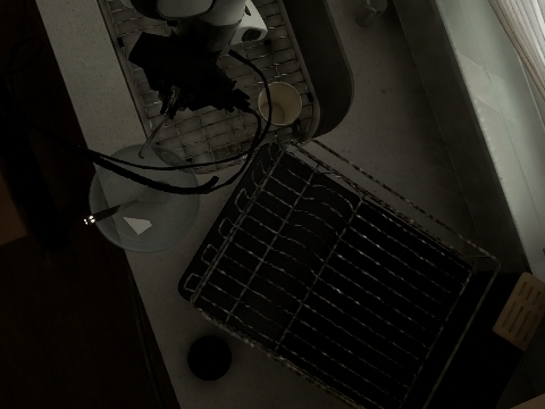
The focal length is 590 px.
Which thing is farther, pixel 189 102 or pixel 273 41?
pixel 273 41

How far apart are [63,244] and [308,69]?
931mm

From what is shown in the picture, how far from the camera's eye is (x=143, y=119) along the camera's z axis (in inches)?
48.80

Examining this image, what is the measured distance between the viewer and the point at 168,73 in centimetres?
72.9

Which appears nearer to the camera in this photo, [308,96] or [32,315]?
[308,96]

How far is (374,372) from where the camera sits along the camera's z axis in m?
0.987

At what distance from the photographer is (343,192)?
1017 millimetres

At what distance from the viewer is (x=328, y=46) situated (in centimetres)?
116.5

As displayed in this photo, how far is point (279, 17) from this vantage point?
1.312 meters

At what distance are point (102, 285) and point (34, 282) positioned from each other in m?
0.210

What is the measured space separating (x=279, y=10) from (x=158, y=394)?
0.849 meters

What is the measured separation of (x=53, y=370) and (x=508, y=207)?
4.808 ft

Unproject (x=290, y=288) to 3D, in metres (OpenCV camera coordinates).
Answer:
(0.030, 0.141, 0.989)

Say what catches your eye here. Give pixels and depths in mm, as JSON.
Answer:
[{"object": "slotted tan block", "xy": [531, 291], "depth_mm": 922}, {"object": "sink grid", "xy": [266, 42], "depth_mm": 1296}, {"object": "sink stopper", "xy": [208, 355], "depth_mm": 989}, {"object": "dish drying rack", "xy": [354, 286], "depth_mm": 990}]

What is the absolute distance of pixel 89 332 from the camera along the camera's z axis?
6.056ft

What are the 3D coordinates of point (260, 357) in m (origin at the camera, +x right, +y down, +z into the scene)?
(-0.021, 0.269, 1.031)

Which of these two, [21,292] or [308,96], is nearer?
[308,96]

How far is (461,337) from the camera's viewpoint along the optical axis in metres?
0.919
